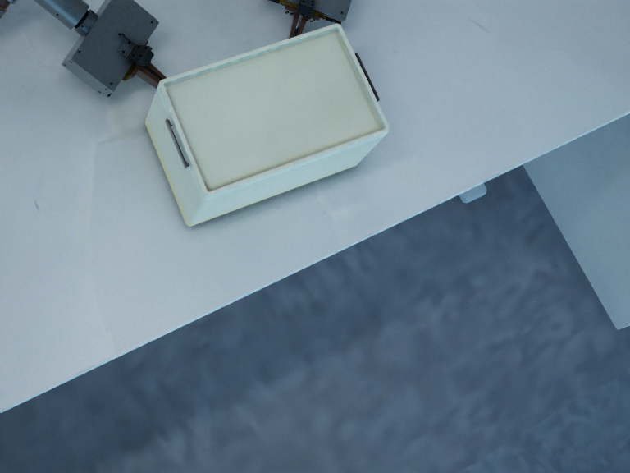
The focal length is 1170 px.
Prompt: Depth to the spot at column 448, row 38, please.
Response: 2.09 m

Prompt: For this photo, is the spot at column 225, row 325 or the spot at column 106, row 333 closer to the camera?
Response: the spot at column 106, row 333

Prompt: How far away from the viewer does the spot at column 177, row 466 sit?
Response: 2.59 m

Prompt: Between the spot at column 394, row 186 and the spot at column 225, row 325, what's the distance?
Response: 0.83 m

Prompt: Estimate how far from the lens the spot at column 394, row 186 is.
Response: 2.00 m

Prompt: What distance separates the spot at column 33, row 313 from the camera?
Response: 1.79 m

Prompt: Tell me the distance from the viewpoint to the spot at column 43, row 68.
Response: 1.89 m

